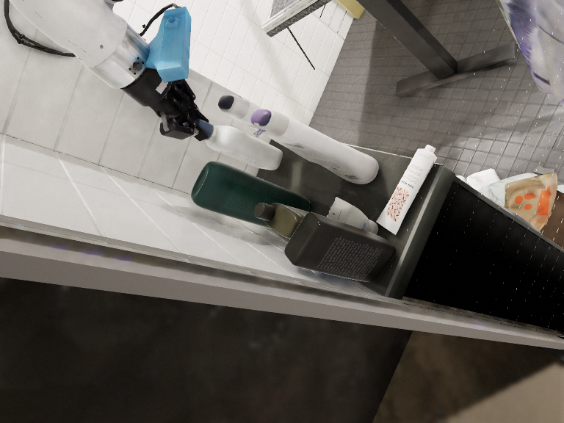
how about the black shower gel bottle @ (359, 252), is it farther than 50 in from the camera
Options: Yes | No
Answer:
No
Distance between the white lotion bottle @ (304, 137) and the white tube @ (407, 190) please
Options: 4.2 in | 6.7 in
Answer:
6.7 in
How far off is the white tube @ (407, 190) from whoever took this picture?
Options: 21.9 in | 42.0 in
Answer:
21.9 in
how much further back is the white pump bottle @ (260, 156) compared to the white lotion bottle @ (304, 137)
Options: 15.1 in | 24.8 in | 9.2 in | 40.8 in
Answer:
9.2 in
What's the distance to the surface at (192, 276) from the camera position?
Options: 22.2 in | 13.9 in
Answer:
13.9 in
depth from camera for the surface at (545, 410)
Options: 9.6 in | 101.5 in | 46.2 in | 21.0 in
Answer:
46.2 in
Depth of the surface at (533, 393) from the viewer?
Options: 88.5 in | 47.5 in
Answer:
47.5 in
